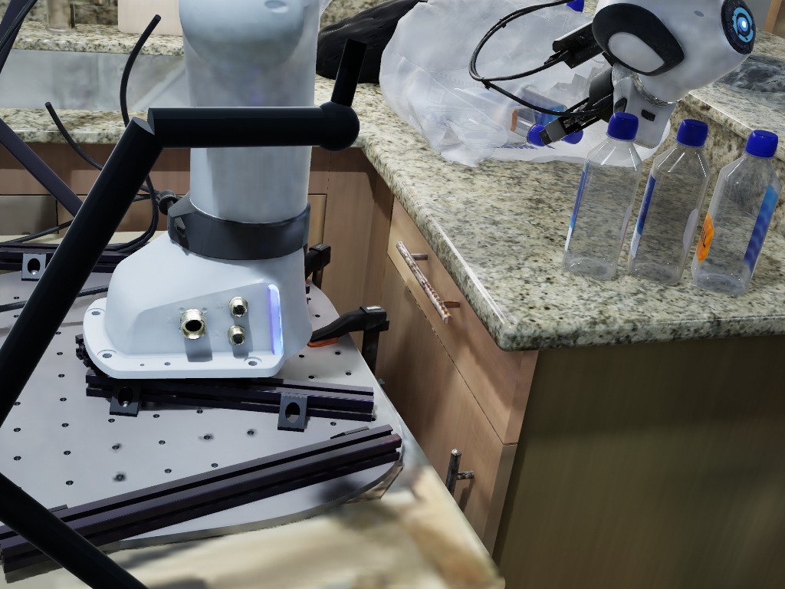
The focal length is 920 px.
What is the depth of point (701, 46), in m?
1.043
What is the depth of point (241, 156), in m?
0.792
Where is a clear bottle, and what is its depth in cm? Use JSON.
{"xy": [617, 172], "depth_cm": 97.5}
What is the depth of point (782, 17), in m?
2.047
